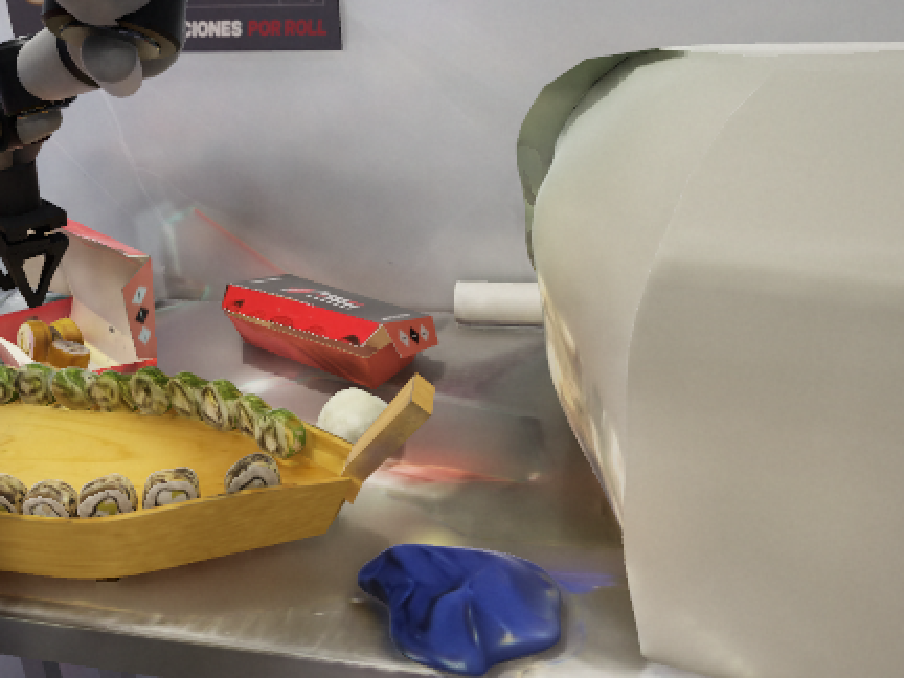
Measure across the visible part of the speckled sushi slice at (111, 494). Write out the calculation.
Actual size ≈ 4.2 cm
Edge pixels: (79, 494), (137, 494)
Apparent size = 137 − 79 = 58 px
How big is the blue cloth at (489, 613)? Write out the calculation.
Actual size ≈ 13.1 cm
Edge pixels: (383, 606), (560, 618)
Apparent size = √((560 − 383)² + (618 − 606)²) = 177 px
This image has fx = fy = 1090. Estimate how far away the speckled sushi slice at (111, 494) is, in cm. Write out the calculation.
Distance from the camera = focal length × actual size ÷ apparent size = 1090 × 4.2 ÷ 58 = 78.9 cm
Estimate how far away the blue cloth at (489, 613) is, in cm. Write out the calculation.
Distance from the camera = focal length × actual size ÷ apparent size = 1090 × 13.1 ÷ 177 = 80.7 cm
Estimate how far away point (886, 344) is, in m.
0.580
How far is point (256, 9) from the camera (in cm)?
115.9
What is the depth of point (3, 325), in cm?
122.0
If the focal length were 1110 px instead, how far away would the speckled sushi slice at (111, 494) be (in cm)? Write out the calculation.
Distance from the camera = focal length × actual size ÷ apparent size = 1110 × 4.2 ÷ 58 = 80.4 cm
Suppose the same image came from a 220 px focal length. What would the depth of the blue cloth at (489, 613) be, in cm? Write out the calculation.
Distance from the camera = focal length × actual size ÷ apparent size = 220 × 13.1 ÷ 177 = 16.3 cm
